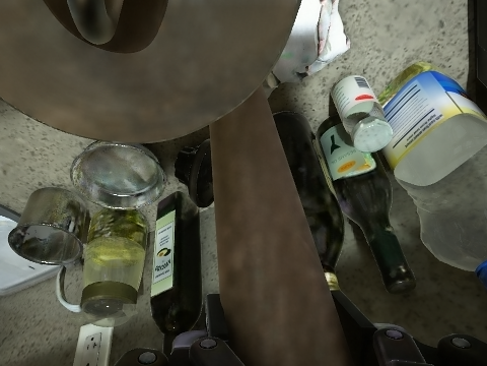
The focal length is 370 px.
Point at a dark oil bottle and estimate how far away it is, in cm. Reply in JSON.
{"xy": [181, 284], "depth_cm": 49.2}
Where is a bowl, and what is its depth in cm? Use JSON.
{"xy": [93, 168], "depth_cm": 54.4}
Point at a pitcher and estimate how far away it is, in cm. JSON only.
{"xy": [107, 240], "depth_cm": 56.4}
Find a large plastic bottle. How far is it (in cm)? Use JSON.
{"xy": [444, 138], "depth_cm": 37.8}
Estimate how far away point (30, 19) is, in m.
0.114
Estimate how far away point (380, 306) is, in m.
0.417
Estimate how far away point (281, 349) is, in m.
0.119
